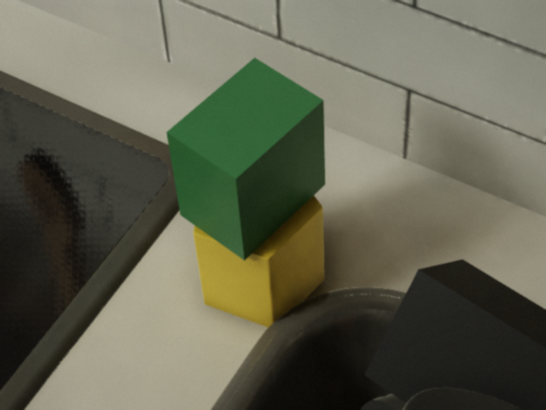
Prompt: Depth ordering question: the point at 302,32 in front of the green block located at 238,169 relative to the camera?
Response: No

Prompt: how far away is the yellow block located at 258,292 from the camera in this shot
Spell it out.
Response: Three hundred ninety-nine millimetres

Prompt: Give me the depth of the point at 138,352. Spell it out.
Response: Four hundred eleven millimetres

